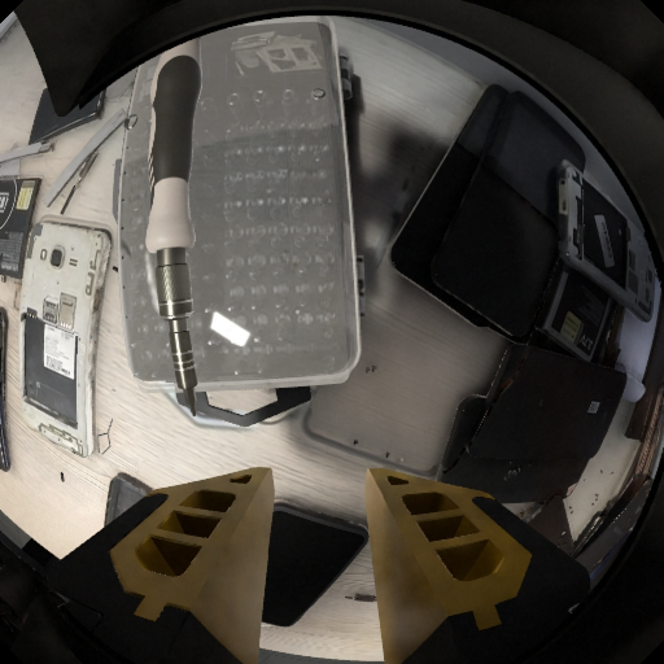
More than 6.6 cm between the camera and the white open phone at (68, 313)? Answer: Yes.
Roughly how far is pixel (449, 188) from the black phone at (520, 186) in the actual scene, in centimeters? Answer: 4.5
What's the spatial distance between the white open phone at (68, 313) and pixel (502, 323), in centimeters? Answer: 24.8
please estimate depth for pixel (121, 86)
In centimeters, please. Answer: 12.3
depth of the black phone at (520, 186)
In centimeters, please. Answer: 14.1
